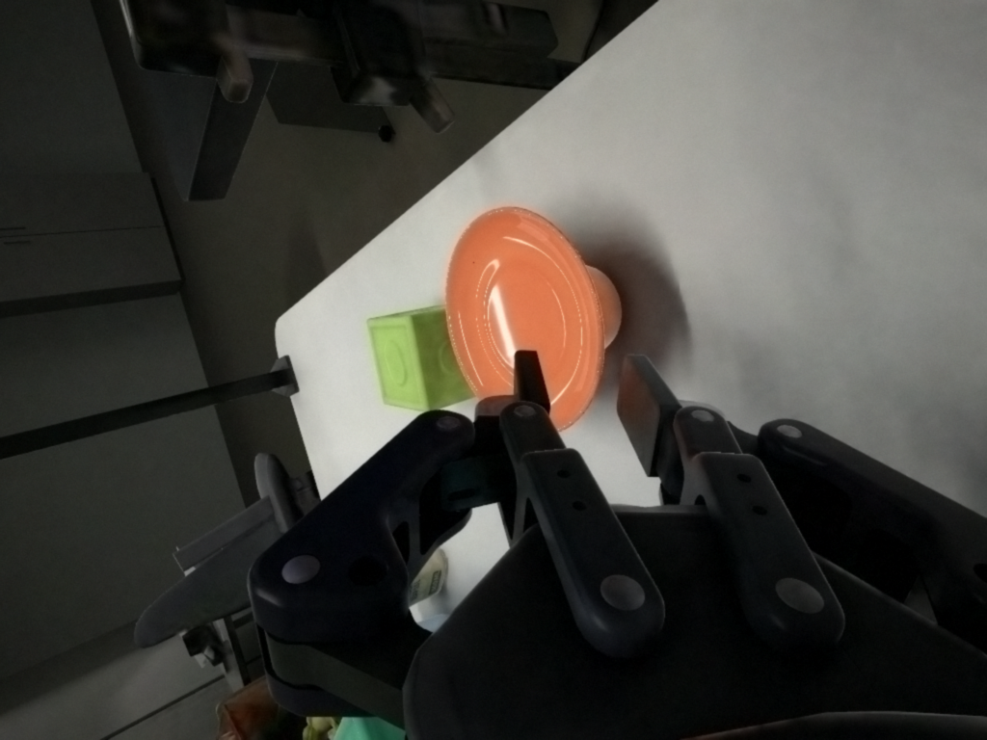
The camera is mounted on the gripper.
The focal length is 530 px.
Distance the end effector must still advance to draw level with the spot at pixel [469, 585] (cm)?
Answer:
15.0 cm.
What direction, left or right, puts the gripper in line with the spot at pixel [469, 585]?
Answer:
Left.
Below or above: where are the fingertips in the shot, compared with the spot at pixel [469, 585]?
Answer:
Above.
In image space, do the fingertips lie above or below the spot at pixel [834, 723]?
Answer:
Above.
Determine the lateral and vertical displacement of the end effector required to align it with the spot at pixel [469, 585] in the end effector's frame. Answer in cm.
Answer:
Left by 4.2 cm, down by 25.9 cm.
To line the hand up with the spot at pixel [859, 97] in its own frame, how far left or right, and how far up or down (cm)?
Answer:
Right by 8.2 cm, up by 8.1 cm.
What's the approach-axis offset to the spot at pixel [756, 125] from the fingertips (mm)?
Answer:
43 mm.
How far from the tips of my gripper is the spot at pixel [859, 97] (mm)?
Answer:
117 mm.
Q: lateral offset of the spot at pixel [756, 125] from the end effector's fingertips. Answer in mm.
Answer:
Right by 64 mm.
